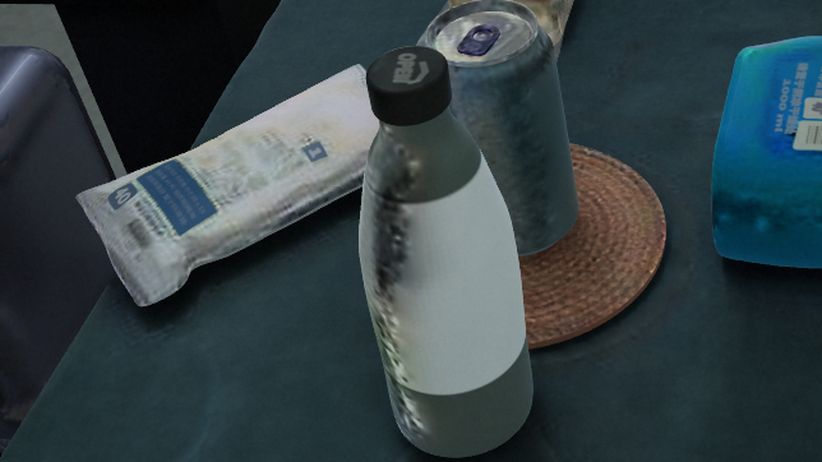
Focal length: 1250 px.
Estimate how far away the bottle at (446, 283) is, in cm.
51.3
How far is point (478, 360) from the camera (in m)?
0.522
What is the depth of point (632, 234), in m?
0.654
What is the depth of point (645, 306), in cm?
62.3
